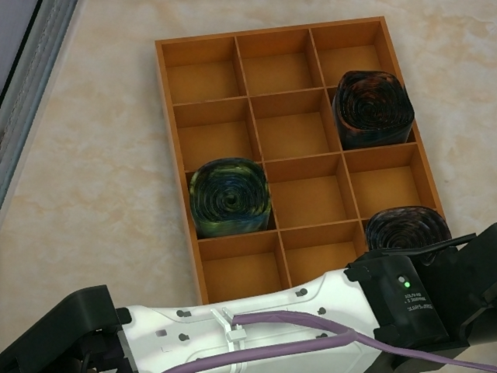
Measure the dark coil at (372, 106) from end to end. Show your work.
Real size ≈ 8.4 cm
Endpoints: (333, 112), (411, 102)
Apparent size = √((411 − 333)² + (112 − 102)²) = 79 px
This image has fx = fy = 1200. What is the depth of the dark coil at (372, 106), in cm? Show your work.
Distance = focal length × real size / apparent size = 1200 × 8.4 / 79 = 127.6 cm
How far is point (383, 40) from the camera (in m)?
1.376
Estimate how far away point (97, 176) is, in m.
1.305
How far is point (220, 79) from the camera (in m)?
1.378
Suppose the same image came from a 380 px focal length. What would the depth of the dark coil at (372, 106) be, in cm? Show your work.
Distance = focal length × real size / apparent size = 380 × 8.4 / 79 = 40.4 cm
